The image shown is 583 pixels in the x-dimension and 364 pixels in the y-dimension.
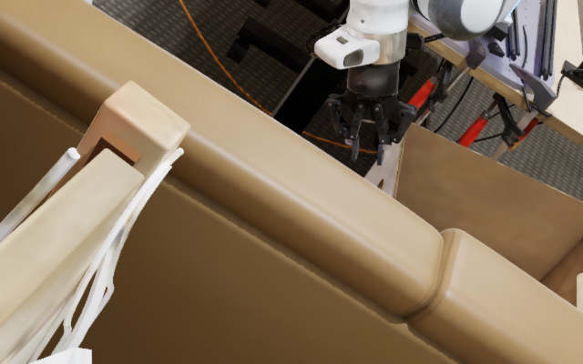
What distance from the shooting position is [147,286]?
1.277 m

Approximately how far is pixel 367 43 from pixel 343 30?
54 mm

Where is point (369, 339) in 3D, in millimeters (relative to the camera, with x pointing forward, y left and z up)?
(1225, -94, -192)

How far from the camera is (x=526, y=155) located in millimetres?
3403

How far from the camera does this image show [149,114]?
0.794 metres

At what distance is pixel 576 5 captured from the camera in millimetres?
2418

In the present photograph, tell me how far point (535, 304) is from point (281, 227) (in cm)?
32.6

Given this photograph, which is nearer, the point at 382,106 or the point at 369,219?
the point at 369,219

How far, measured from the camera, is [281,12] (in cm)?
319.5

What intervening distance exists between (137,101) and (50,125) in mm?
377

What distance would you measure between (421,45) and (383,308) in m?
0.480

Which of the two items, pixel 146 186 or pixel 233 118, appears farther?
pixel 233 118

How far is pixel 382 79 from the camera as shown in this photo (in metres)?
1.455

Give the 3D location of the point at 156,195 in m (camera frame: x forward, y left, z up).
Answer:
(1.168, 0.156, -0.015)

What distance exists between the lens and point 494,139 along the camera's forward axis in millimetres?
3356

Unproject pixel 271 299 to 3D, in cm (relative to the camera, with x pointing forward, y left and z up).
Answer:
(122.8, 2.4, -14.3)

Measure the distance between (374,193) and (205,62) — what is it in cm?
165.7

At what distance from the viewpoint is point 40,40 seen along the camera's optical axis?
1.071 metres

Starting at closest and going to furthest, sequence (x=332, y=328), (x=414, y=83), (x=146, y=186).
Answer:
(x=146, y=186)
(x=332, y=328)
(x=414, y=83)

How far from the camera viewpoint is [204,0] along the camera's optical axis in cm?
299.9

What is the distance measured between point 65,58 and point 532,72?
3.768 feet

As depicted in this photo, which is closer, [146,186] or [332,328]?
[146,186]

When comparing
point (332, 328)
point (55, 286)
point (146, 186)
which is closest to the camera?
point (55, 286)
